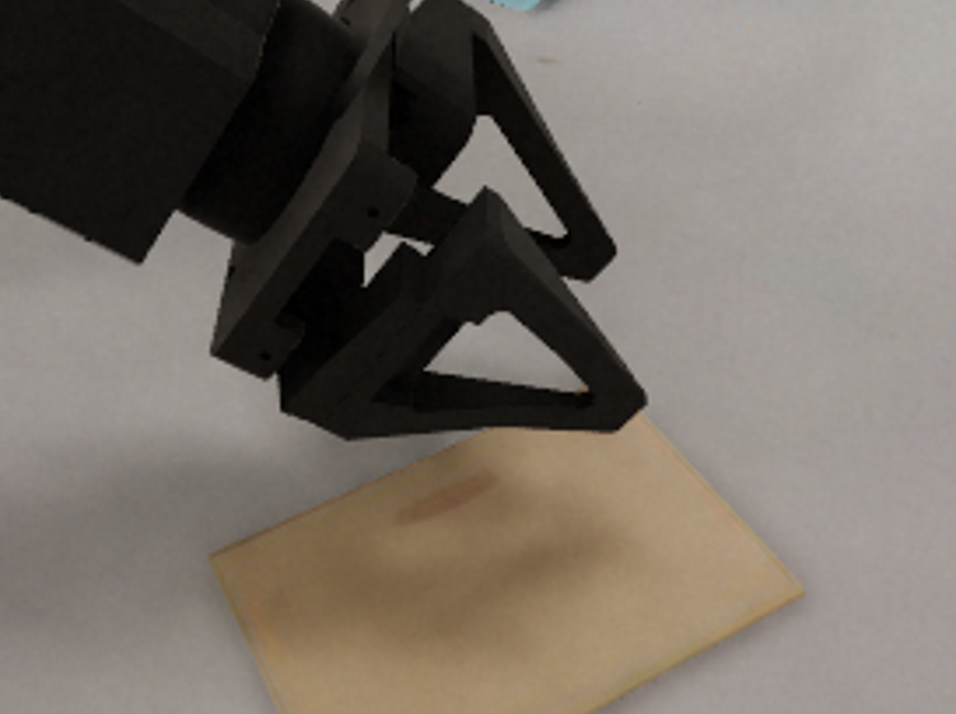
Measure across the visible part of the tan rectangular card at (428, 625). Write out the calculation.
Physical size ≈ 14.1 cm
Edges: (273, 703), (710, 485)
Size in the image = √((710 − 273)² + (703 − 485)²) = 488 px
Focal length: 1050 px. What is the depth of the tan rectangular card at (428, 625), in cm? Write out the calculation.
Depth = focal length × physical size ÷ size in the image = 1050 × 14.1 ÷ 488 = 30.3 cm
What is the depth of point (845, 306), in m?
0.379
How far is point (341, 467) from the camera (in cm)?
33.8
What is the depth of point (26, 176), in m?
0.210
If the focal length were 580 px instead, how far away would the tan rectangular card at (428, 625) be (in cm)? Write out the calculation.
Depth = focal length × physical size ÷ size in the image = 580 × 14.1 ÷ 488 = 16.8 cm
